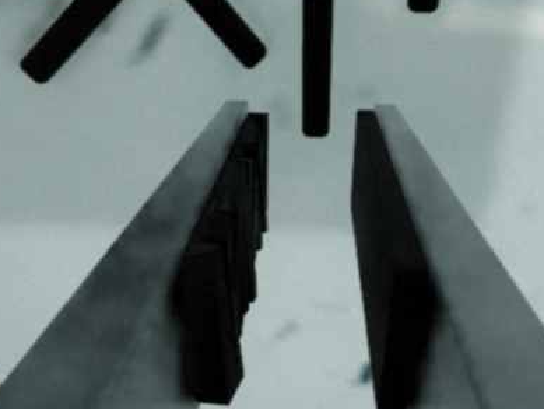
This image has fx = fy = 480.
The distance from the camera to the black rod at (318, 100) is 88 mm.
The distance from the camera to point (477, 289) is 37 mm.
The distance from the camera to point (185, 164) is 60 mm.
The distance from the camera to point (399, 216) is 48 mm.
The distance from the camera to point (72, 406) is 29 mm.
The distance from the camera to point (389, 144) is 65 mm.
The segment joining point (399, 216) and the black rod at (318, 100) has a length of 45 mm.
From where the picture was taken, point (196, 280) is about 44 mm away.
